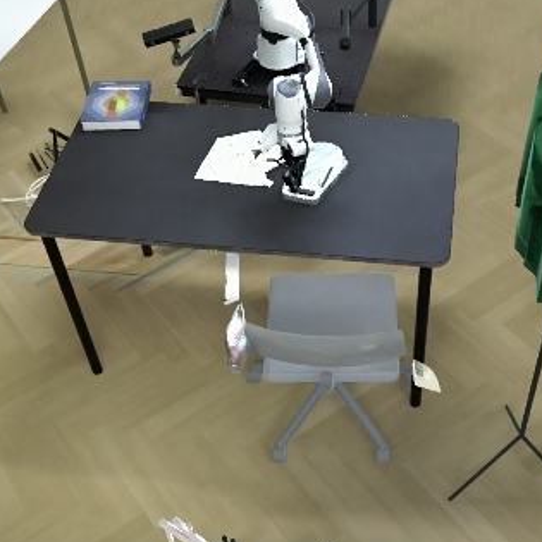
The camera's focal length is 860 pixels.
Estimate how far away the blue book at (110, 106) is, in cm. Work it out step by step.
True size ~ 22.1 cm
Opposite edges: (84, 106), (147, 106)
Size in the image = 147 - 84 = 63 px
Distance from the camera = focal length * true size / size in the image = 860 * 22.1 / 63 = 301.7 cm
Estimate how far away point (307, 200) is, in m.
2.654
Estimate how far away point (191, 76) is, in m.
3.110
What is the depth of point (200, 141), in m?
2.890
